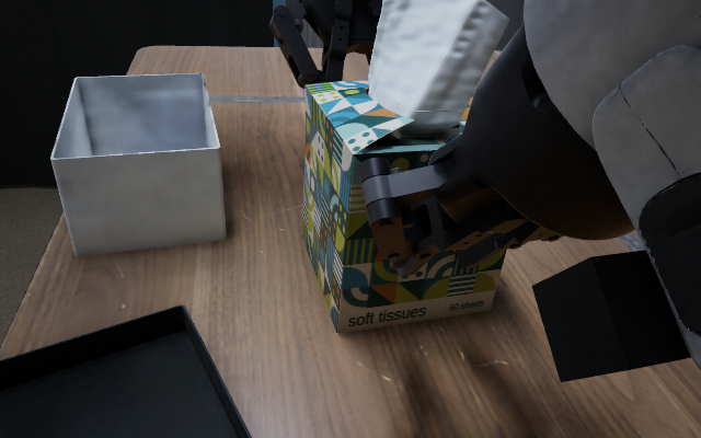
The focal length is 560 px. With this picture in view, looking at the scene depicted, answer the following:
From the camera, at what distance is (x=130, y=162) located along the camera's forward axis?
1.245 ft

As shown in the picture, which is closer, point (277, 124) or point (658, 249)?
point (658, 249)

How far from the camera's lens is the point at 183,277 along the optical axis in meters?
0.396

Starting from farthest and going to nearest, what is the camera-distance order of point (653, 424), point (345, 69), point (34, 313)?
1. point (345, 69)
2. point (34, 313)
3. point (653, 424)

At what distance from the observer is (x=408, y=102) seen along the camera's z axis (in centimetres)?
31.5

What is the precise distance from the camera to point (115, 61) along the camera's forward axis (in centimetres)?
191.0

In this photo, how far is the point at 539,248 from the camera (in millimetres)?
455

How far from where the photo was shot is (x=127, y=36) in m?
1.862

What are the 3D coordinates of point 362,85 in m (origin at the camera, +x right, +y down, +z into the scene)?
(0.008, -0.089, 0.375)

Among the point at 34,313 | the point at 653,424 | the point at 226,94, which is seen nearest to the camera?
the point at 653,424

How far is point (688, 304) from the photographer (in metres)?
0.116

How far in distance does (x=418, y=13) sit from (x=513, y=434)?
0.788 feet

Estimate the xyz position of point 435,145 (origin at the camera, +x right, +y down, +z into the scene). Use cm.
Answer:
(4.7, -4.1, 30.8)

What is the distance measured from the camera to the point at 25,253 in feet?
5.857

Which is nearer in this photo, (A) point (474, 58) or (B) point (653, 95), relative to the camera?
(B) point (653, 95)

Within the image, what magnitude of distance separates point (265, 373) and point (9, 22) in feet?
6.291

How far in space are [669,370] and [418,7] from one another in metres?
0.272

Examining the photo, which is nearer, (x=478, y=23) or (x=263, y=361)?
(x=478, y=23)

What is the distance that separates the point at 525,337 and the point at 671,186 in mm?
268

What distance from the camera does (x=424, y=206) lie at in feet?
0.839

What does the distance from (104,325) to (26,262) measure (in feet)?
5.388

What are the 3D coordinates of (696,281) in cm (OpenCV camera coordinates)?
(7.1, 1.3, 11.5)

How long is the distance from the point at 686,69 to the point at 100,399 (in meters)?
0.307
